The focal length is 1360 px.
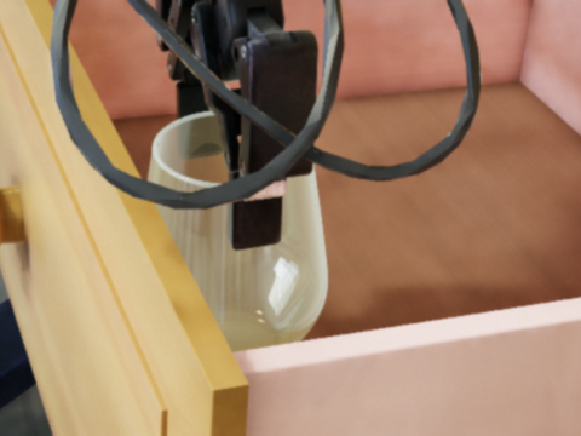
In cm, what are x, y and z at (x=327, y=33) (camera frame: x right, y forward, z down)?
(1.2, 42.6, -5.8)

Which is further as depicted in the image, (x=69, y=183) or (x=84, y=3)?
(x=84, y=3)

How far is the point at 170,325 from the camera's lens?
0.396m

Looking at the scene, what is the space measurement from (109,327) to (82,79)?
0.115 meters

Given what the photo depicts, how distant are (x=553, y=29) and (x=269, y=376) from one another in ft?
1.915

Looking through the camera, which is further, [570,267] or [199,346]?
[570,267]

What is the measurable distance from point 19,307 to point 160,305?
27.2 centimetres

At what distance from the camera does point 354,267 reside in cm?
74.8

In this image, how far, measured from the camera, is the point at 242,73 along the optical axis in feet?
1.674

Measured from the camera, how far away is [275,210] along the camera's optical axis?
0.567 meters

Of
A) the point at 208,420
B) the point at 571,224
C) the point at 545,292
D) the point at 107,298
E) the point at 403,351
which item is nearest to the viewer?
the point at 208,420

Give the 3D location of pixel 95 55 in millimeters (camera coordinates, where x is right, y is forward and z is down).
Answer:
(-122, 852, -102)

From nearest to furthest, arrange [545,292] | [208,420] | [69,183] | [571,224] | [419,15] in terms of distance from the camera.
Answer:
[208,420], [69,183], [545,292], [571,224], [419,15]

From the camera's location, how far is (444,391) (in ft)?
1.395

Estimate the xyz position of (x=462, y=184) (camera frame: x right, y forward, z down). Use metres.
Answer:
(0.106, 0.837, -0.021)

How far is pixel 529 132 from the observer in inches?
35.64

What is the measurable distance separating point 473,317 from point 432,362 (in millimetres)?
21

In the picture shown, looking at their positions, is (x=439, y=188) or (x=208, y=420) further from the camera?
(x=439, y=188)

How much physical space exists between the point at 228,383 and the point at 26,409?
2.994 ft

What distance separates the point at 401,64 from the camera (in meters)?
0.934

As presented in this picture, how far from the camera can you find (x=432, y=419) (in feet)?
1.409

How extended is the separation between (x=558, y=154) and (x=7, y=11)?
40.8cm

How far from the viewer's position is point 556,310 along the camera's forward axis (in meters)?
0.432
